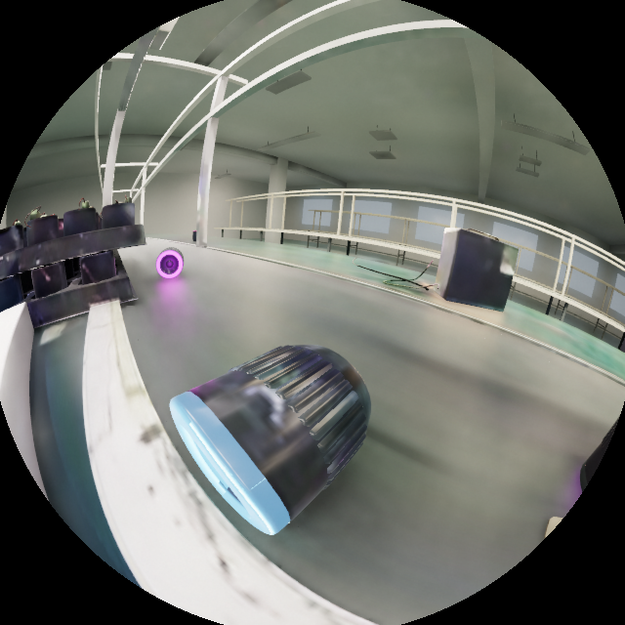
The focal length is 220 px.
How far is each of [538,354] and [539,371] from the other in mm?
67

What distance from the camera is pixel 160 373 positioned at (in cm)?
13.7

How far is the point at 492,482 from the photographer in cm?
6.8

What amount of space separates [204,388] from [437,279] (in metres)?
0.493

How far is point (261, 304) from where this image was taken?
0.291m

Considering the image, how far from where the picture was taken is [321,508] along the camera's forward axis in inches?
2.76

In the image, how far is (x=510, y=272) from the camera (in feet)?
1.105

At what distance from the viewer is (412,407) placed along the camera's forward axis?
0.133 m

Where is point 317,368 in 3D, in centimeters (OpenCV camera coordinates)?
(0.2, 1.9, 7.4)

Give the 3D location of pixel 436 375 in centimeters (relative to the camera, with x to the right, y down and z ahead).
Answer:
(10.7, 5.5, 16.9)

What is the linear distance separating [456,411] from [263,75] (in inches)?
36.78

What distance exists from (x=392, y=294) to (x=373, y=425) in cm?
31.9

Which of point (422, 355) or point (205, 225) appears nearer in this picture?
point (422, 355)

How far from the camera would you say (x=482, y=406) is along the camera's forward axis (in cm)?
12.8

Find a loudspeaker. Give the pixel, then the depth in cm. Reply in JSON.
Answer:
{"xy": [168, 268], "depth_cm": 37.1}

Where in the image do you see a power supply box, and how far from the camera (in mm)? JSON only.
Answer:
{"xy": [484, 284], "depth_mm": 358}

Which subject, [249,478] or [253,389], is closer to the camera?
[249,478]

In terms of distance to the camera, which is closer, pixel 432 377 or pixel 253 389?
pixel 253 389

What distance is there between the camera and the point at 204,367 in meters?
0.154
